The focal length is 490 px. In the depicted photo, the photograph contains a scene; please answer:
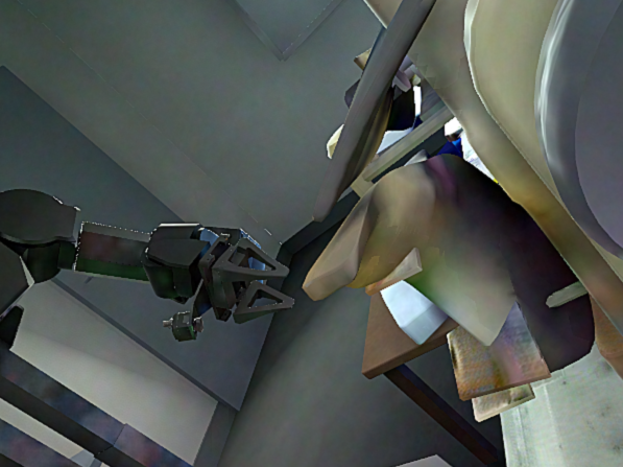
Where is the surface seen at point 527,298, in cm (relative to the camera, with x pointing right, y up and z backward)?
(9.8, -3.0, -22.1)

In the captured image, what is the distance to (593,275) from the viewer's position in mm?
189

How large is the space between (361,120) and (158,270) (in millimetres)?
548

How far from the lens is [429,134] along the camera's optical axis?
0.193 m

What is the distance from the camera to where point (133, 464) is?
829mm

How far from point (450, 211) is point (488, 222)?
0.079 ft

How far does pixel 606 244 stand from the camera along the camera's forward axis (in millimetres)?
109

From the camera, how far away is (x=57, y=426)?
80.9 centimetres

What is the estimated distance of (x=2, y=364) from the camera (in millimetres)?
758

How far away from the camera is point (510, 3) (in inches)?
4.71

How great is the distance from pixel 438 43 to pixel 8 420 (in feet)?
7.187

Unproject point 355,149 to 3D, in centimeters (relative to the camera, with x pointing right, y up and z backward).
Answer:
(1.3, 2.4, -14.5)

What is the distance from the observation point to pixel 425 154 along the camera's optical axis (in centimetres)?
156.1

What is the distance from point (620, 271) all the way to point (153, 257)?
0.572 metres

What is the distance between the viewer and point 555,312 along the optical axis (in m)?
0.220

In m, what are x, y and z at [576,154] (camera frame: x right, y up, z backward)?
(0.051, 0.015, -0.096)
